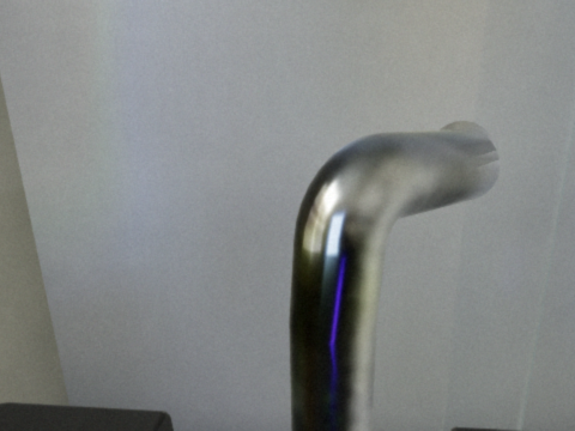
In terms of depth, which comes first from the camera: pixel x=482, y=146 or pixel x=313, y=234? Pixel x=313, y=234 sits closer.
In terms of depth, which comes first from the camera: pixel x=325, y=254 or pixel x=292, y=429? Pixel x=325, y=254 sits closer.
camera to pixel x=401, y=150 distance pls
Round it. Roughly 9 centimeters from the viewpoint.
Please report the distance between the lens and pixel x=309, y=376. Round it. Approximately 10 centimeters.
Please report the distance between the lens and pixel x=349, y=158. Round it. 9 centimeters or so.
